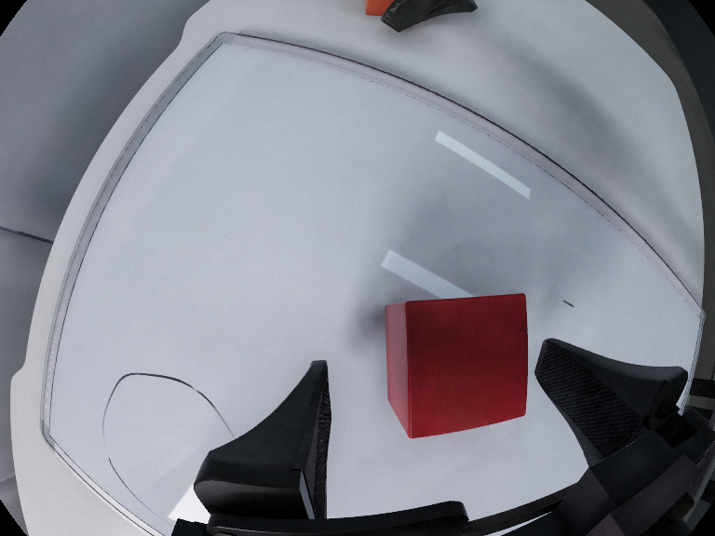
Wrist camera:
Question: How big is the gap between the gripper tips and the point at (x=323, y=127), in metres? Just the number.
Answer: 0.147

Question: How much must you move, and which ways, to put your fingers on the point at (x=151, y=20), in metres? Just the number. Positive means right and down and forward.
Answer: -0.244, -0.274, +0.145

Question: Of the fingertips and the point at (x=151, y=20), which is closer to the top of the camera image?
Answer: the point at (x=151, y=20)

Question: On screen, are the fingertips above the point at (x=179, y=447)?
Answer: yes

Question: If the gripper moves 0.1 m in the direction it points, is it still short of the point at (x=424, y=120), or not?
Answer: no

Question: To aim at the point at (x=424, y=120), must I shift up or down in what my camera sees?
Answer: up

